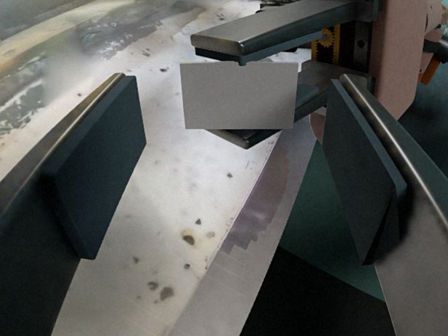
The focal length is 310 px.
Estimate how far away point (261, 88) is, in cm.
8.7
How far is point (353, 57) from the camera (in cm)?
14.4
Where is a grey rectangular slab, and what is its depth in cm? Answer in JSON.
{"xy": [212, 100], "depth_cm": 8.8}
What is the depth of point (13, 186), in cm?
3.5
